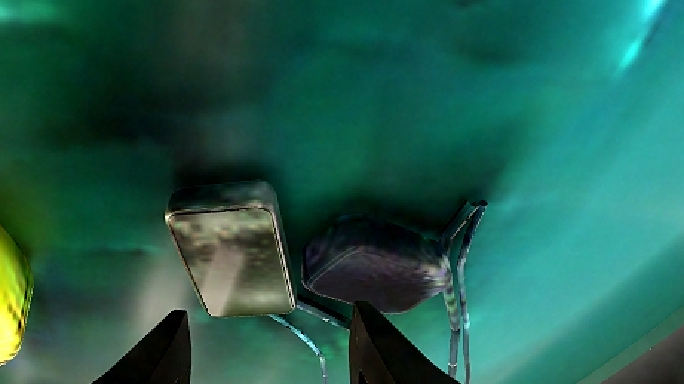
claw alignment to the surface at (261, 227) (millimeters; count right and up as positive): (-2, 14)
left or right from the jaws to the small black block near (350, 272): right
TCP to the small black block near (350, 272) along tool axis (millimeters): 22
